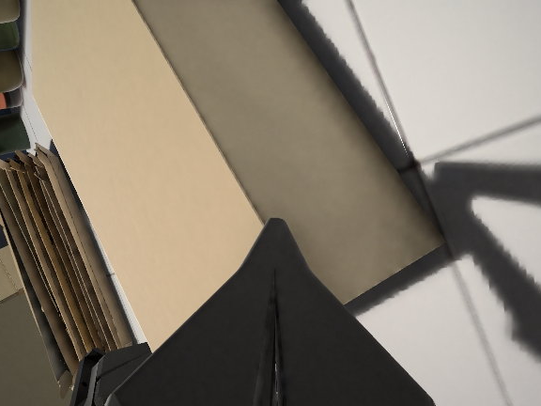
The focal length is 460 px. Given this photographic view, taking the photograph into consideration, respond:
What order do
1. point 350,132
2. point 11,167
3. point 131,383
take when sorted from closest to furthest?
point 131,383 → point 350,132 → point 11,167

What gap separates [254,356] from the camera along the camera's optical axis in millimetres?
67

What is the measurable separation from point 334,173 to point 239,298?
8.2cm

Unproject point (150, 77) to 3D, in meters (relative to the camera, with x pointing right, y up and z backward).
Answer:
(-0.042, 0.044, -0.161)

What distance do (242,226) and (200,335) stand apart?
0.229 ft

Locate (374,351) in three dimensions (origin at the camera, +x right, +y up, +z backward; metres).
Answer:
(0.016, -0.022, -0.068)

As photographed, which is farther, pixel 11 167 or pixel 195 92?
pixel 11 167

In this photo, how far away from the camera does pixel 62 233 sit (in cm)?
67.8

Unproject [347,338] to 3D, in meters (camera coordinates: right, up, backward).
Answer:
(0.012, -0.021, -0.071)

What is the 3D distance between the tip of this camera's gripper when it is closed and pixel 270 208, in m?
0.010

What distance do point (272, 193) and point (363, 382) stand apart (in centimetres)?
8.5

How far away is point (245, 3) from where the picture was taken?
18.3cm

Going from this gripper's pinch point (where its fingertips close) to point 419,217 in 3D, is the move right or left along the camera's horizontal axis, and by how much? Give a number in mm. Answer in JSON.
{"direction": "right", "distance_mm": 51}

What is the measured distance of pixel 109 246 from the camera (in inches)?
10.41

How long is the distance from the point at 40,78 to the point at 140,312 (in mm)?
153

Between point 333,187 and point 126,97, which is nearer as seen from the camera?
point 333,187

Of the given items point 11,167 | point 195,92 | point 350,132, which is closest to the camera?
point 195,92

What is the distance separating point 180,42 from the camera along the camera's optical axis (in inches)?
6.21

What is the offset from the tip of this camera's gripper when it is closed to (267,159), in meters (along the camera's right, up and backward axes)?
(-0.003, 0.023, -0.015)

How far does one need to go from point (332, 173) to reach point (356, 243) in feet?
0.087

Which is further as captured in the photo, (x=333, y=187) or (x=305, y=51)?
(x=305, y=51)

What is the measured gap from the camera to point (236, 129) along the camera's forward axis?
0.486ft

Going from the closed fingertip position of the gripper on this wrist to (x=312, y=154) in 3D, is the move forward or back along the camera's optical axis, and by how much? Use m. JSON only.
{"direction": "forward", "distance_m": 0.024}

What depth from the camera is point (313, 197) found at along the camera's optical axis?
0.481 ft

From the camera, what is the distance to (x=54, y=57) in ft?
0.799

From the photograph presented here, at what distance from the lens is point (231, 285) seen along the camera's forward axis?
0.089 m

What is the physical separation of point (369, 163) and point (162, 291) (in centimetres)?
11.5
